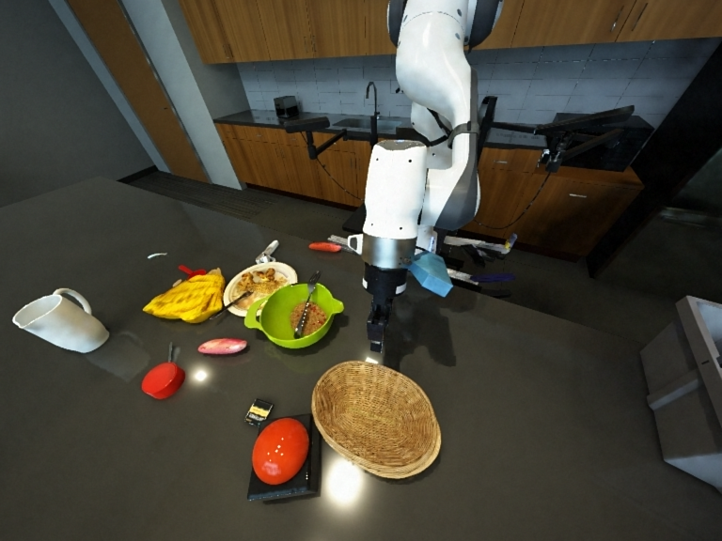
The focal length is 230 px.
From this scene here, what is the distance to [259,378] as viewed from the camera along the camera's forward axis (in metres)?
0.55

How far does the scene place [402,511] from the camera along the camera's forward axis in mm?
379

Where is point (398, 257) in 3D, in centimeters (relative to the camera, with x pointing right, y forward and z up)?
(5.5, 34.4, 1.9)

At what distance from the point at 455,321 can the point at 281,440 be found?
19.08 inches

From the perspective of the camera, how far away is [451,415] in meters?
0.47

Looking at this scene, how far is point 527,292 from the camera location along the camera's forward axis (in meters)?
1.83

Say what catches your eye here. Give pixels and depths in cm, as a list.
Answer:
- brown food [263, 287]: 73.9 cm
- red domed black box [290, 468]: 34.8 cm
- plate [282, 271]: 79.5 cm
- woven basket [386, 458]: 38.2 cm
- green mixing bowl [281, 333]: 61.1 cm

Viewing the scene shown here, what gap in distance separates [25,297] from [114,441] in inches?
29.64

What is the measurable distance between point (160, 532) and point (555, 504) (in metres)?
0.65

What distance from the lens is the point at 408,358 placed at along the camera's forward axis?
22.18 inches

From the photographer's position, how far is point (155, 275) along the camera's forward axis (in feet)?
2.71

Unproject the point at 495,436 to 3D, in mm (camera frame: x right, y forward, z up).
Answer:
(260, 445, -320)

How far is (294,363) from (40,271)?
3.671 ft

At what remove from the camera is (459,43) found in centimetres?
35.9

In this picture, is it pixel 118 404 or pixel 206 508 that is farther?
pixel 118 404

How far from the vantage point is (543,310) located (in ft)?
5.59

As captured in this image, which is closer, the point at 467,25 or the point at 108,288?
the point at 467,25

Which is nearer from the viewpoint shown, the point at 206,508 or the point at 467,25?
the point at 206,508
